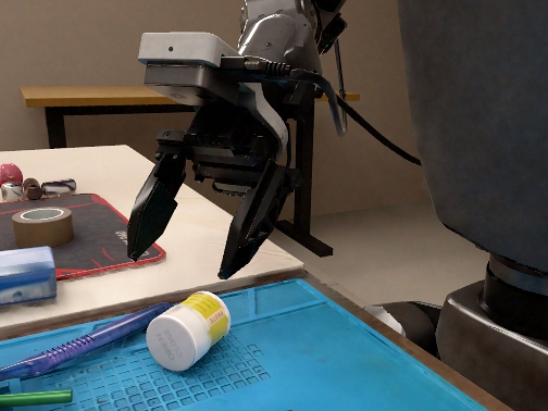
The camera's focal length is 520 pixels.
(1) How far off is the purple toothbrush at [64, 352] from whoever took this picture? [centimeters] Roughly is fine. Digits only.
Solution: 30
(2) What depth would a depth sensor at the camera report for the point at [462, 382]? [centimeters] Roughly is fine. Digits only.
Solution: 30
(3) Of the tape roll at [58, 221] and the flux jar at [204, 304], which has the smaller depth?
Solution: flux jar
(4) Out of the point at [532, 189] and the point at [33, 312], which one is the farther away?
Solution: point at [33, 312]
